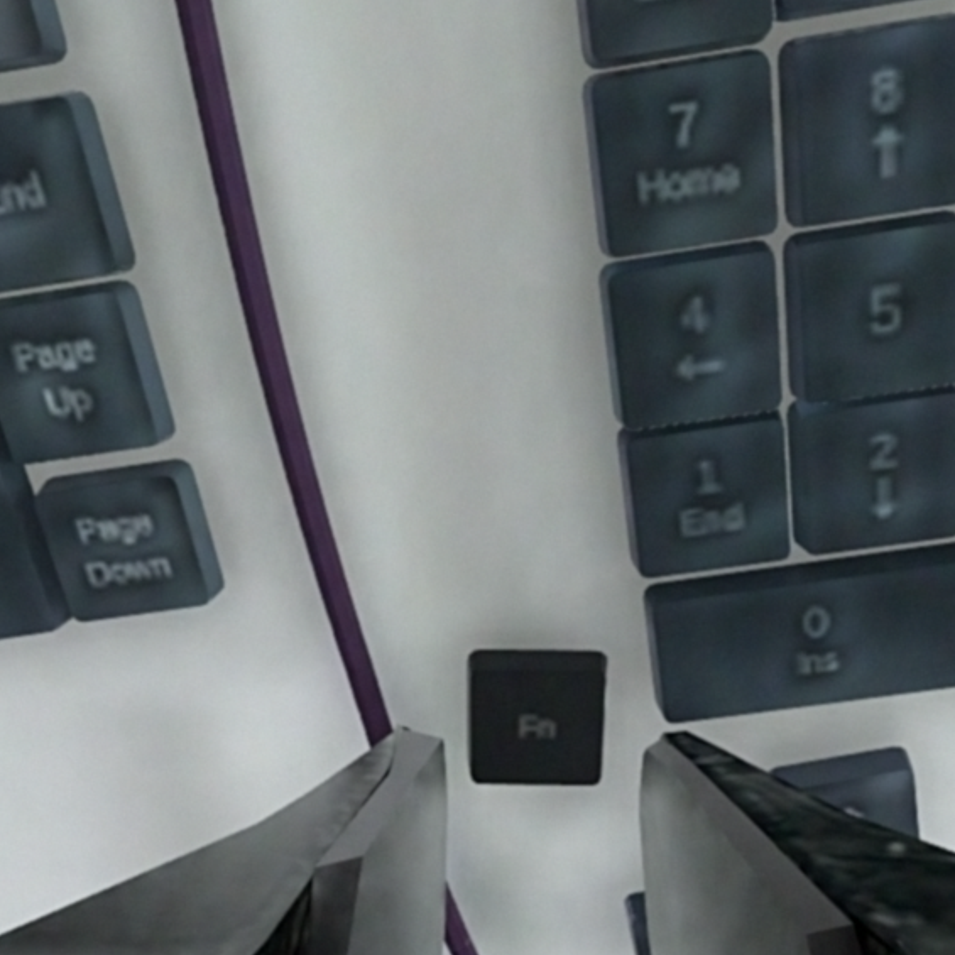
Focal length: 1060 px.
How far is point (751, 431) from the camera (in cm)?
10.4
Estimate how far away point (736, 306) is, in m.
0.099
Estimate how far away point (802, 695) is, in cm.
11.4
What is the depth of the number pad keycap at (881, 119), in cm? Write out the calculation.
True size ≈ 1.6 cm
Edge pixels: (867, 25), (896, 214)
Apparent size = √((896 - 867)² + (214 - 25)²) = 191 px
Depth = focal length · true size / apparent size = 1060 · 1.6 / 191 = 8.9 cm
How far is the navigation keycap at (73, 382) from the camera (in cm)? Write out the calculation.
True size ≈ 1.6 cm
Edge pixels: (48, 291), (93, 454)
Apparent size = √((93 - 48)² + (454 - 291)²) = 169 px
Depth = focal length · true size / apparent size = 1060 · 1.6 / 169 = 10.0 cm
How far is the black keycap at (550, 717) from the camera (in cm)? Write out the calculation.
True size ≈ 1.5 cm
Edge pixels: (466, 717), (604, 717)
Apparent size = 604 - 466 = 138 px
Depth = focal length · true size / apparent size = 1060 · 1.5 / 138 = 11.5 cm
